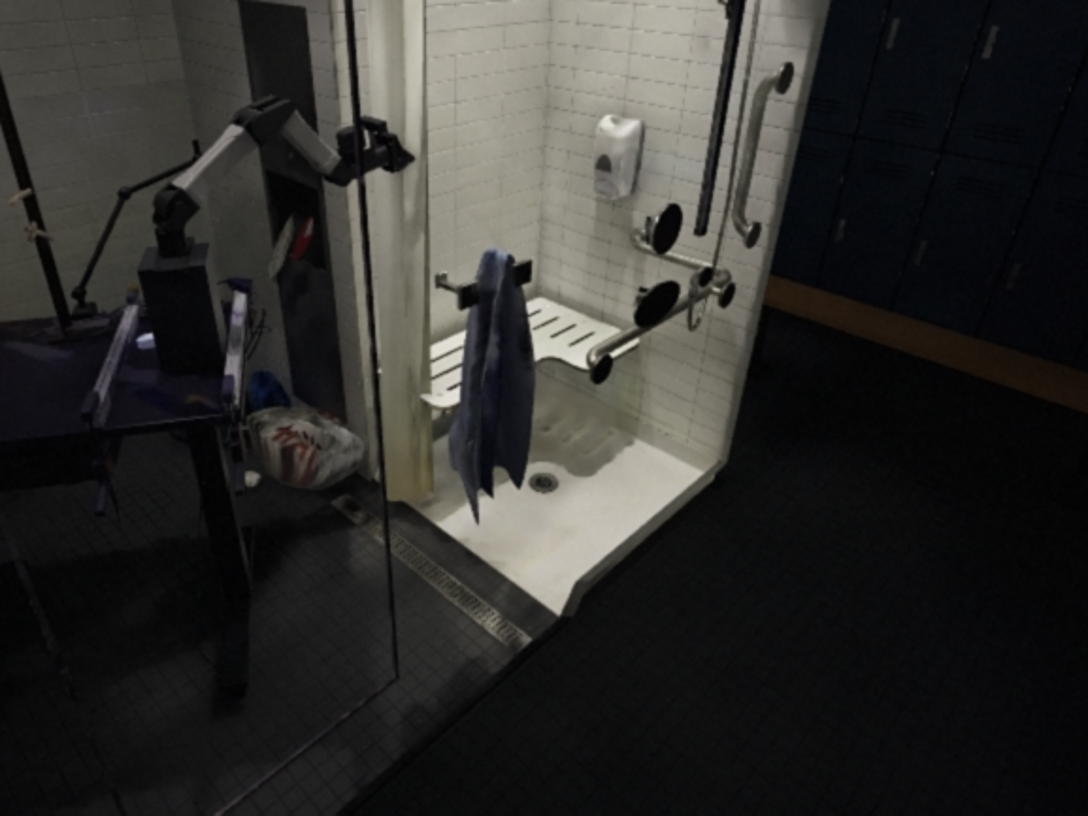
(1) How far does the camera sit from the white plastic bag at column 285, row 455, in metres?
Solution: 2.68
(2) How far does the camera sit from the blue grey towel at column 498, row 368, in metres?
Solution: 1.73
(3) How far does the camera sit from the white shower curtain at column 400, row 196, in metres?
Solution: 2.12
